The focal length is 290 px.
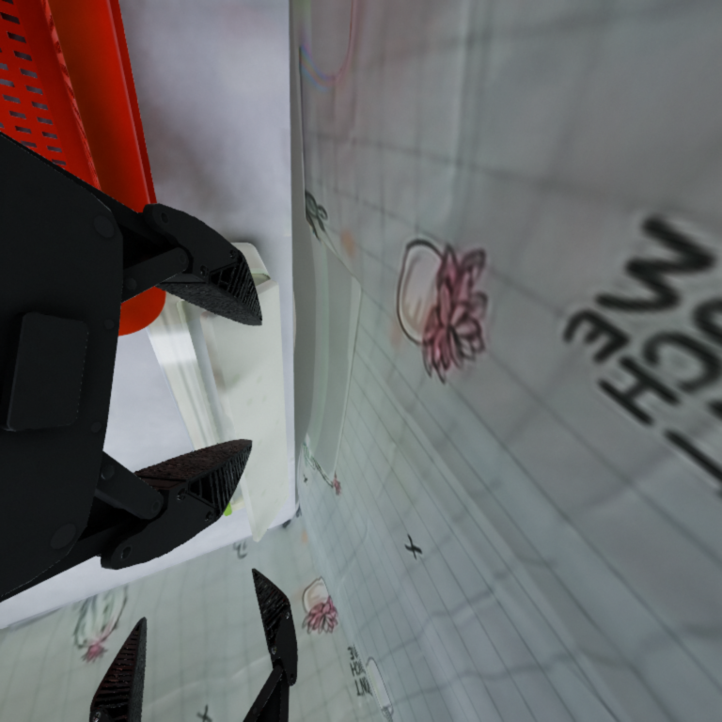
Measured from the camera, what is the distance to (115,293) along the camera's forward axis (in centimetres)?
6.9

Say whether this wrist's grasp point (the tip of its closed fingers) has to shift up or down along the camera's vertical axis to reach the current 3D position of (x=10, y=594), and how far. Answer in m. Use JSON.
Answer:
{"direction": "down", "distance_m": 0.039}

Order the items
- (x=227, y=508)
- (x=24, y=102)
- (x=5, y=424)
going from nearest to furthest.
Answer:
(x=5, y=424)
(x=24, y=102)
(x=227, y=508)

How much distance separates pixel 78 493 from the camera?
0.063m

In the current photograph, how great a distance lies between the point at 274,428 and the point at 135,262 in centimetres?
23.2

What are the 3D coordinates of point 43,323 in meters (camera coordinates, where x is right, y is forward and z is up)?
(-0.058, 0.053, 0.007)

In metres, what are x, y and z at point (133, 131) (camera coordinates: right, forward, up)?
(-0.101, 0.129, 0.102)

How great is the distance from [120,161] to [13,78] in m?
0.115

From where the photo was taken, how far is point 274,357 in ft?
0.827

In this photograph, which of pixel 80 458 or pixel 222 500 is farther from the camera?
pixel 222 500

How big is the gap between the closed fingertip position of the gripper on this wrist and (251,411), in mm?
63

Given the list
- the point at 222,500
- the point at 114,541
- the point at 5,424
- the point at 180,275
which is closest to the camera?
the point at 5,424

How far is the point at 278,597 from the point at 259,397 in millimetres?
203

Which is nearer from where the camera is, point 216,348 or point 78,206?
point 78,206

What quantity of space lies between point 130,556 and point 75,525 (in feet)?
0.131

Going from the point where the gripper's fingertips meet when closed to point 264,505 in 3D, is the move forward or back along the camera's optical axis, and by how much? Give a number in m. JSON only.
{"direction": "forward", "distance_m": 0.149}

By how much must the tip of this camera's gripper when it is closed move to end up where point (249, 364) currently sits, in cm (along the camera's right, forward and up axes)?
(-1.5, 2.5, 1.2)

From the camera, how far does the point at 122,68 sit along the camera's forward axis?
0.121m

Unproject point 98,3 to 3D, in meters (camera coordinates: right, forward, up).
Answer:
(-0.095, 0.105, 0.130)

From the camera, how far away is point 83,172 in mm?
196

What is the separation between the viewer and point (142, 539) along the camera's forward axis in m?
0.095

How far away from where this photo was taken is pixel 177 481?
11.5 centimetres

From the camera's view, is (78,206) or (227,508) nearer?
(78,206)

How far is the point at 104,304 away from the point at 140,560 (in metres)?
0.084

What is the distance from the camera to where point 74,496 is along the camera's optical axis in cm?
6.2

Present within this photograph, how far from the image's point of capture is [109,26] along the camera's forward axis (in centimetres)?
11.0

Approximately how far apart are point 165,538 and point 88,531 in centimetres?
2.6
